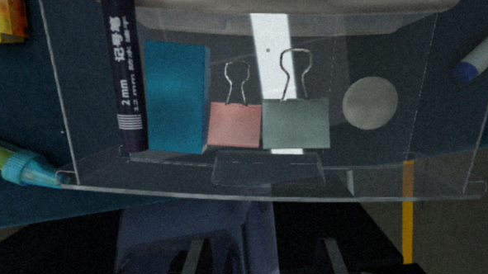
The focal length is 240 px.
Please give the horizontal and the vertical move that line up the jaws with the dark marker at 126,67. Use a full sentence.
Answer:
The planar move that aligns the end effector with the dark marker at 126,67 is 3.0 inches to the left and 2.9 inches up.
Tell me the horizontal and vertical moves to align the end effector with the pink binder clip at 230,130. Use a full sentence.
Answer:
The lateral and vertical move bringing the gripper in line with the pink binder clip at 230,130 is 0.8 inches to the left and 1.4 inches up.
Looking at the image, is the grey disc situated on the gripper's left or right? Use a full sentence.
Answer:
Relative to my fingers, the grey disc is on my right.
